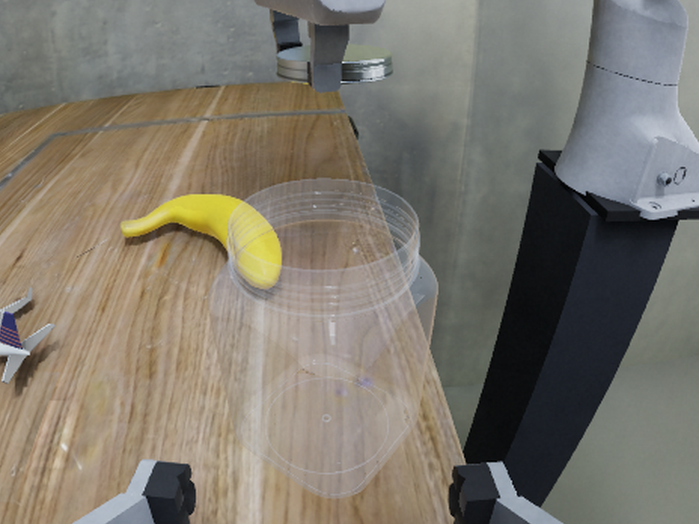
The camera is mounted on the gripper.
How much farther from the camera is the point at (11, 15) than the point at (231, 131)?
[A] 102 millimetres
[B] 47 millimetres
A
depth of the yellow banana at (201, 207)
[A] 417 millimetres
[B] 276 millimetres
A
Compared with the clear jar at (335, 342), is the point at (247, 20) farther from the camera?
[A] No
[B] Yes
B
